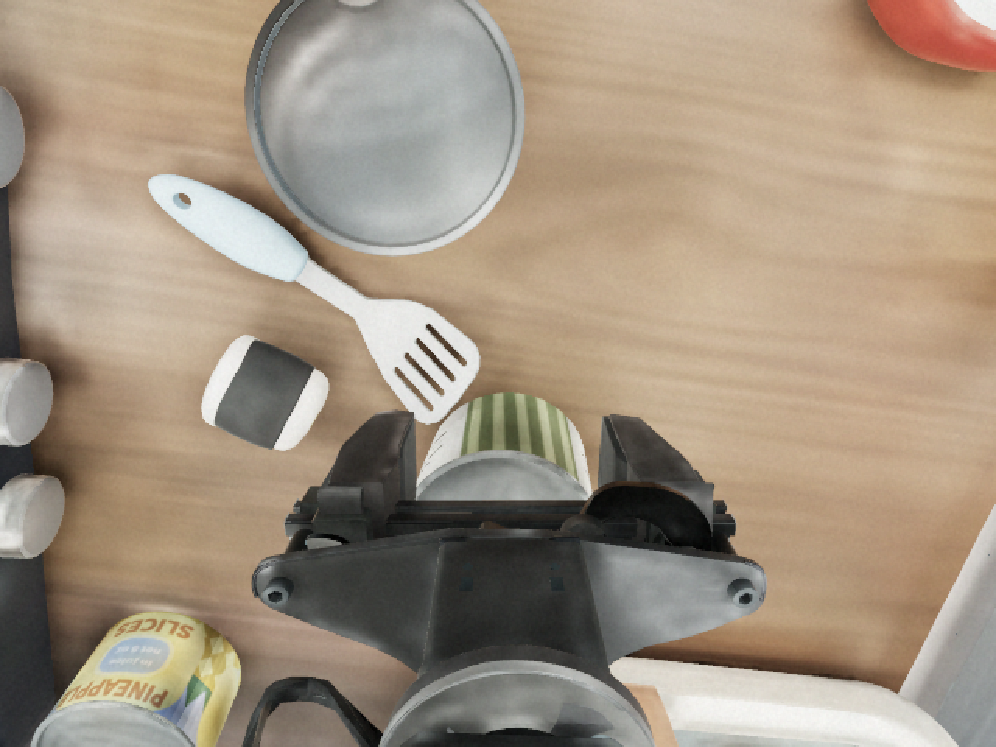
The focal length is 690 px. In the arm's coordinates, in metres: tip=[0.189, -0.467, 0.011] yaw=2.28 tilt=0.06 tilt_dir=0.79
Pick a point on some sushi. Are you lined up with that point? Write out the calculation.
Sushi: pixel (268, 392)
Going straight down, the gripper lands at: (503, 368)
Error right in the picture: about -0.078 m
Error up in the picture: about 0.004 m
Picture right, in the arm's axes = (cos(yaw), sin(yaw)) = (cos(2.28), sin(2.28)) = (-0.651, 0.759)
Picture up, in the arm's axes = (-sin(yaw), cos(yaw)) = (-0.759, -0.651)
Move = error right * picture right + error up * picture up = -0.078 * (-0.651, 0.759) + 0.004 * (-0.759, -0.651) = (0.048, -0.062) m
New position = tip + move = (0.189, -0.467) + (0.048, -0.062) = (0.237, -0.529) m
Distance to move = sqrt(0.048^2 + (-0.062)^2) = 0.078 m
Lined up (within 0.02 m)? 0.078 >= 0.02, so no
